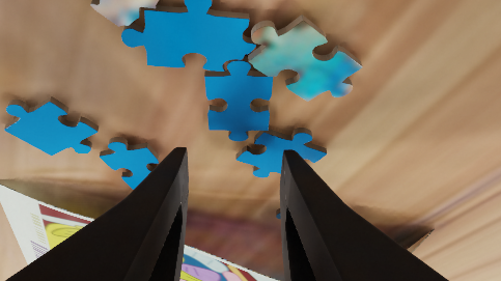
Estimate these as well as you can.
What is the fingertip distance to point [253, 159]?

0.4 inches

What is the lateral distance, with direction, from the gripper tips to point [86, 168]?
[A] left: 1.8 inches
[B] right: 1.8 inches

A

Say the depth of point [230, 219].
[A] 6.4 inches
[B] 13.0 inches
[C] 3.1 inches

A

